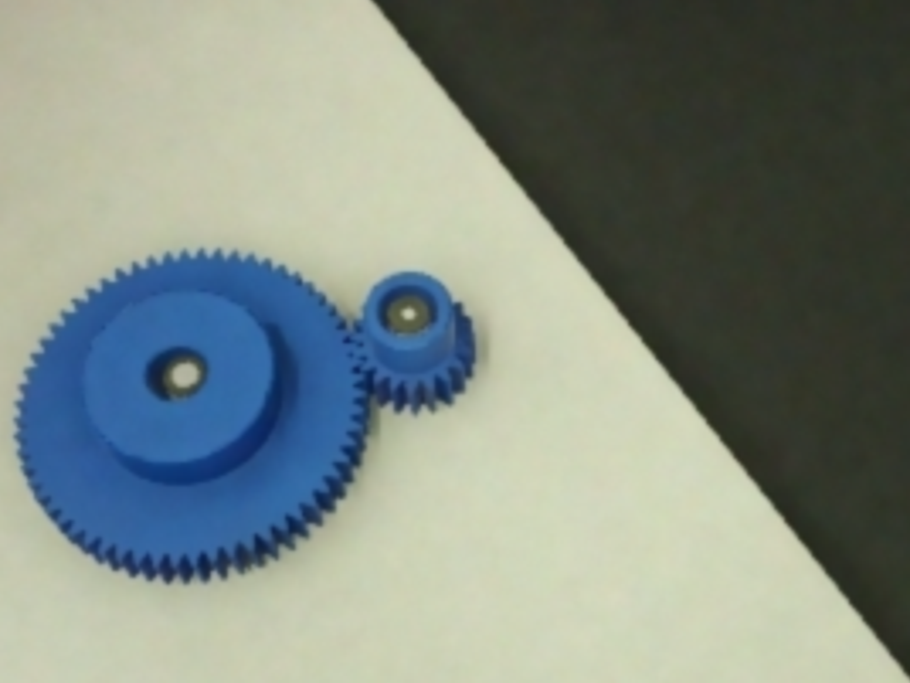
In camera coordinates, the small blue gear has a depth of 25 centimeters.
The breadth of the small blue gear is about 2 centimeters.
